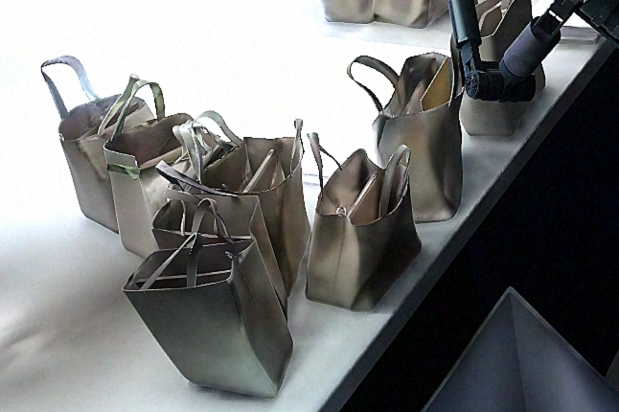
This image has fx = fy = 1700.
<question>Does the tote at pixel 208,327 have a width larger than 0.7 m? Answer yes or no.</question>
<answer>No.</answer>
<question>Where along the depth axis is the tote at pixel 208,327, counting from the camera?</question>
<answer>3.30 m.</answer>
